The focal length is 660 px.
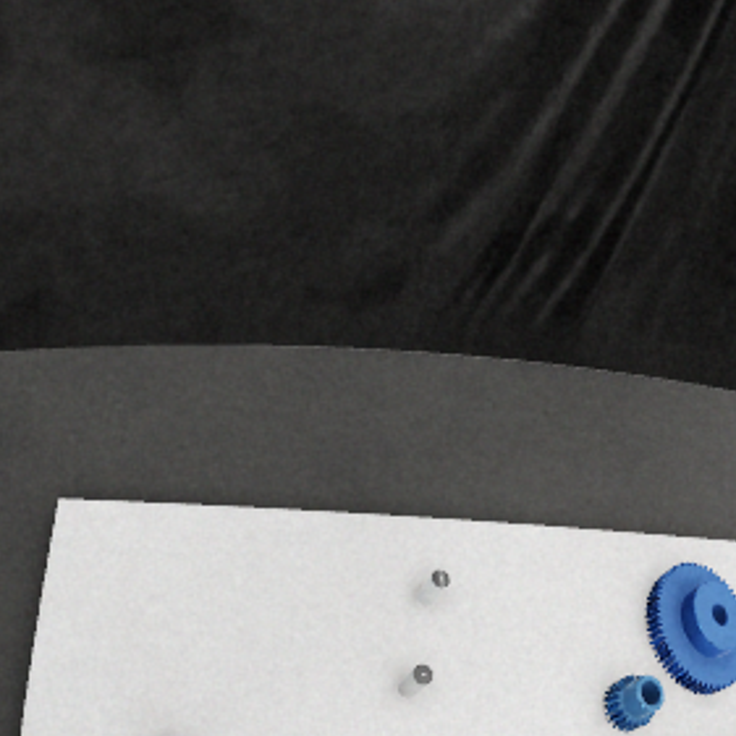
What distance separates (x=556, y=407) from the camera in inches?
14.13

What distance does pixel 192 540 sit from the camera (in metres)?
0.248

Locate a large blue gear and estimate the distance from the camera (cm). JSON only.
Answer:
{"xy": [698, 616], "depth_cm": 25.8}

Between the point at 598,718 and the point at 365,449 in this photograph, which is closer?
the point at 598,718

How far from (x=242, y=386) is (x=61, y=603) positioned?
0.139 meters

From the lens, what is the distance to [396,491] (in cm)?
29.5

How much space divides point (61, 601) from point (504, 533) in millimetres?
191

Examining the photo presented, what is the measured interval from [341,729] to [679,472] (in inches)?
9.77

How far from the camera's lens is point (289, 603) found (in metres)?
0.239

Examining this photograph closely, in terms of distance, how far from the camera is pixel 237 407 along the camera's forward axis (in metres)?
0.308

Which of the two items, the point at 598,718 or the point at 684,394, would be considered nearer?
the point at 598,718

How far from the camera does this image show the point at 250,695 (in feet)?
0.690

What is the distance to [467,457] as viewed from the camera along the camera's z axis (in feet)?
1.045

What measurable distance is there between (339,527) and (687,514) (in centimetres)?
20.2

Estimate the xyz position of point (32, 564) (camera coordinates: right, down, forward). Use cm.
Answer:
(-13.4, 7.6, 23.0)

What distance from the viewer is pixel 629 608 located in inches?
10.85

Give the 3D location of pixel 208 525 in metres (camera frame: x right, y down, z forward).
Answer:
(-0.064, 0.063, 0.254)
